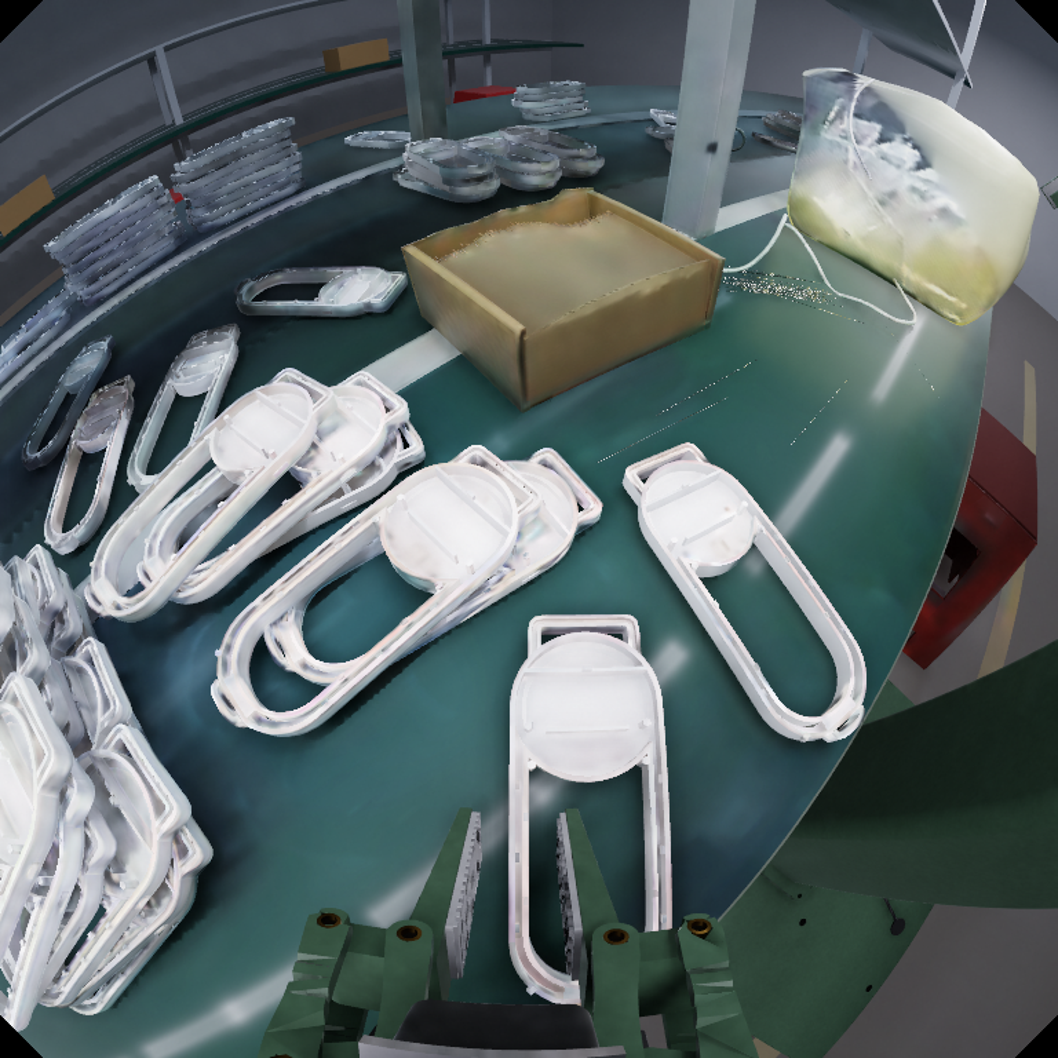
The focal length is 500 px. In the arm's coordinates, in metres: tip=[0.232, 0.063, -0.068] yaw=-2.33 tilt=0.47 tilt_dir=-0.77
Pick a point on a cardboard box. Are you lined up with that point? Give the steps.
Cardboard box: pixel (547, 273)
Where the gripper would land: (519, 835)
Offset right in the picture ≈ 0.015 m
Offset up in the picture ≈ 0.309 m
Picture right, in the arm's axes = (cos(yaw), sin(yaw)) = (cos(-2.33), sin(-2.33)) = (-0.688, -0.725)
Picture up, in the arm's axes = (-sin(yaw), cos(yaw)) = (0.725, -0.688)
Move = offset right × picture right + offset up × picture up = 0.015 × (-0.688, -0.725) + 0.309 × (0.725, -0.688) = (0.214, -0.223) m
Goal = tip + move = (0.232, 0.063) + (0.214, -0.223) = (0.446, -0.160) m
Distance to move = √(0.214² + (-0.223)²) = 0.309 m
Lined up (within 0.02 m)? 0.309 ≥ 0.02, so no
